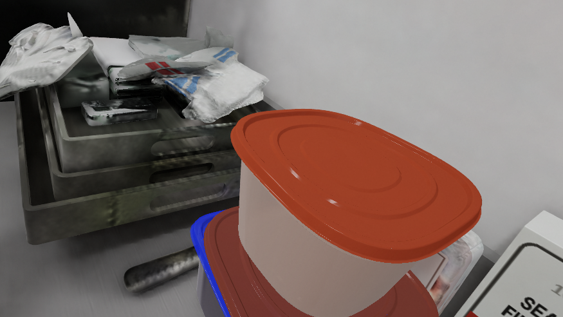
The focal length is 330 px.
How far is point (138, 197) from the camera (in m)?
0.325
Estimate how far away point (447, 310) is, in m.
0.341
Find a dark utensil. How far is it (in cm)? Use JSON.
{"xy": [177, 259], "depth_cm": 34.4}
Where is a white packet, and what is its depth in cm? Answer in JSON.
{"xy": [199, 95], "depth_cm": 44.9}
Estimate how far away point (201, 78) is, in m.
0.463
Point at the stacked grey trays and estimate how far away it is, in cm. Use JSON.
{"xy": [103, 214], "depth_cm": 31.4}
